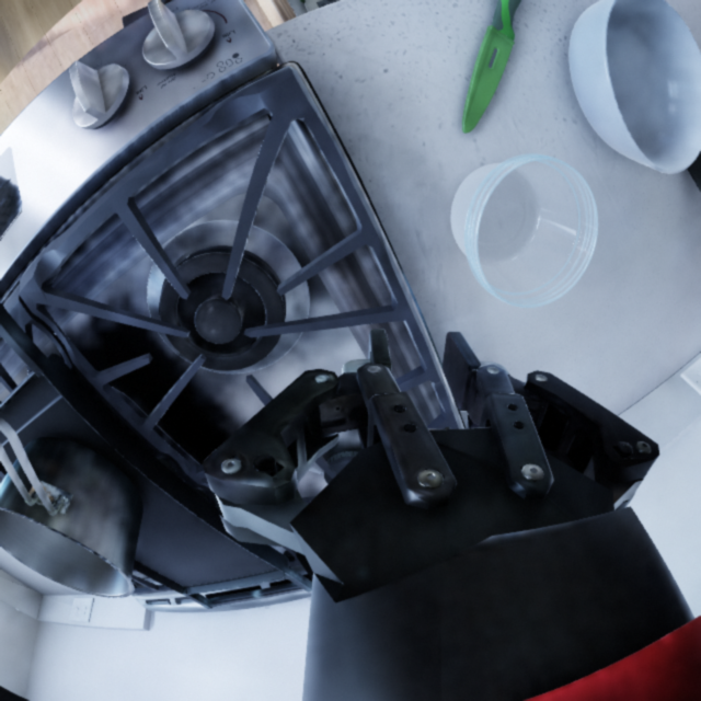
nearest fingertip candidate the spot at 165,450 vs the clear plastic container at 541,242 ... the clear plastic container
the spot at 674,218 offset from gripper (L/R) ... right 37.8 cm
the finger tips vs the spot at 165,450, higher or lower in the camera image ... higher
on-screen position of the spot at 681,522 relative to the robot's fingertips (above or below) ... below
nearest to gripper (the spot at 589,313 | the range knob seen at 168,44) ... the range knob seen at 168,44
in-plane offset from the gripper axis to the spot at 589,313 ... right 24.9 cm and down 4.1 cm
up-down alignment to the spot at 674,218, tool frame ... up 9.5 cm
